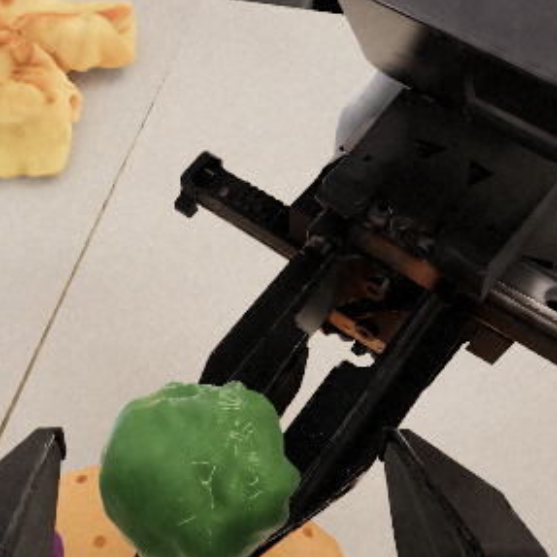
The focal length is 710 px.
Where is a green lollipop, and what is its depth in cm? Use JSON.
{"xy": [181, 449], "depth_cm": 9.1}
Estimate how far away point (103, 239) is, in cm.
59.1
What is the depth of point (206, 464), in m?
0.091
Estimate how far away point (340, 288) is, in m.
0.155
